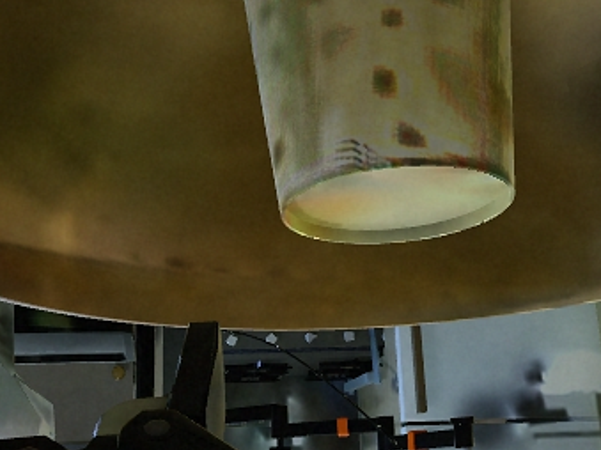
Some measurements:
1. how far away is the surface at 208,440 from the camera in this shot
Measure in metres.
about 0.106 m
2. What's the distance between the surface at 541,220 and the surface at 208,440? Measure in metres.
about 0.233 m
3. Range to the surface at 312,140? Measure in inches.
about 6.9 in
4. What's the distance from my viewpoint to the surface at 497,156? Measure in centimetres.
about 17.5 cm
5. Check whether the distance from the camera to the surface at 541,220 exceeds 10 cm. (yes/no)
yes
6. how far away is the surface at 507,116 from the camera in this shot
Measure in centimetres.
about 18.3 cm
